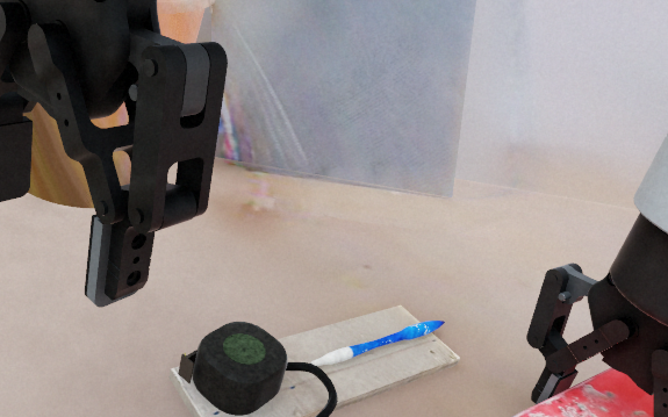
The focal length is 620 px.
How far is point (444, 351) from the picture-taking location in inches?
21.43

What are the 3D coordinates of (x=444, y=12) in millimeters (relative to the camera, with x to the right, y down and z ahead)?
(130, -237, 762)

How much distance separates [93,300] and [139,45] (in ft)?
0.31

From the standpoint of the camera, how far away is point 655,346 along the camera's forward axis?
396 mm

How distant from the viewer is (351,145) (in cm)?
80.2

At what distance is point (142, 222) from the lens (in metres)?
0.19

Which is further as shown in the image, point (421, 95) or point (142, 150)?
point (421, 95)

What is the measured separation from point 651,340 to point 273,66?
0.50 metres

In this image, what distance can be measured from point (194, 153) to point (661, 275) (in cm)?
28.1

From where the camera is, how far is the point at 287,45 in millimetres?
742

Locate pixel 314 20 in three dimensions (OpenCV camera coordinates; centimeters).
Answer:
(-2.5, -22.6, 73.7)

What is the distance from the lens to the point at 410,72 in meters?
0.78

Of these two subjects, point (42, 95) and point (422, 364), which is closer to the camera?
point (42, 95)

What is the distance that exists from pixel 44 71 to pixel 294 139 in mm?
601

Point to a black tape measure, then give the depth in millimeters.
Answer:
(246, 375), 406 millimeters

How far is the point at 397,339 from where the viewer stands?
0.53 metres

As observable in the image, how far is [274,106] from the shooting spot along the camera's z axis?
0.77 meters

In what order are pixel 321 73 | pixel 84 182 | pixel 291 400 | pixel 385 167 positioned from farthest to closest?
pixel 385 167
pixel 321 73
pixel 84 182
pixel 291 400
